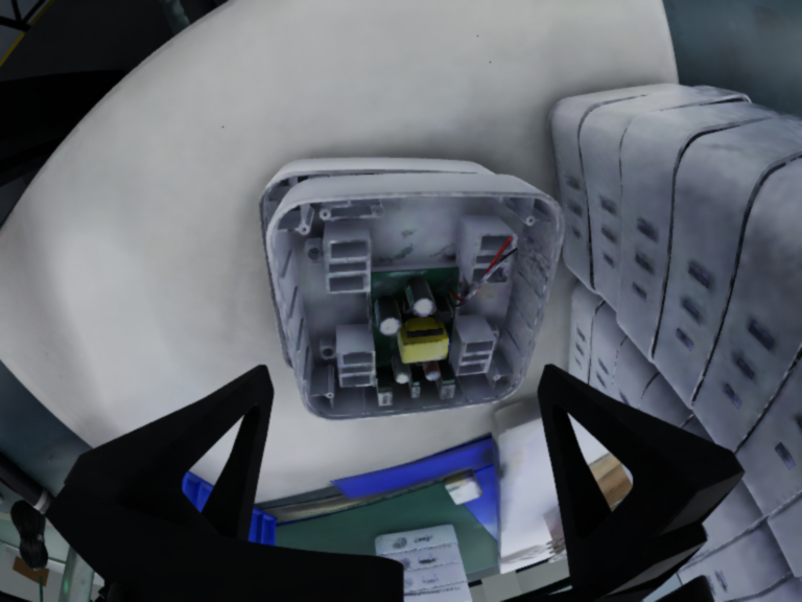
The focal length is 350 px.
- Which way is the surface at (447, 511) from the gripper, left or right? Use a full sentence.
- The surface at (447, 511) is positioned to the gripper's right.
- How far do the arm's fingertips sit from the surface at (300, 164) in cm? Roughly is fine. Use a full sentence.
- The distance separating the surface at (300, 164) from the fingertips is 9 centimeters.
- What lateral offset separates the surface at (458, 41) from the gripper's fingertips in cm? Roughly is fine. Use a full sentence.
- Measured sideways from the fingers, the position of the surface at (458, 41) is 2 centimeters right.
- Along the tool's pointing axis, how far past the tip is the surface at (447, 511) in cm? Roughly is fine. Use a full sentence.
- Along the tool axis, the surface at (447, 511) sits beyond the tool tip by 8 centimeters.
